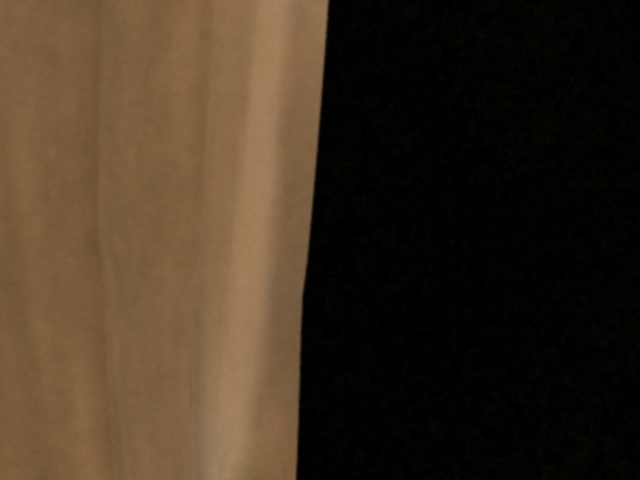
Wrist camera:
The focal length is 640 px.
[request] What's the depth to the point at column 57, row 127?
[reply] 14.3 centimetres
[request] The point at column 225, row 404 closer than 5 centimetres to the lens? Write 1 for yes and 0 for no.
[reply] 0
[request] closer to camera: the point at column 271, row 230 or the point at column 56, row 406?
[reply] the point at column 271, row 230
[request] Measure the straight-line distance from the point at column 271, row 230 to the point at column 225, row 404.
[reply] 2.7 centimetres
[request] How far does the point at column 252, row 99 lie from the point of view of this shot?
[reply] 9.9 centimetres
[request] Need depth of the point at column 236, row 65 from the camera.
[reply] 10.4 centimetres
[request] Estimate depth: the point at column 307, row 158.
[reply] 8.5 centimetres
[request] What is the distance between the point at column 252, row 99 and the point at column 56, row 406, measured point to point?
[reply] 9.8 centimetres
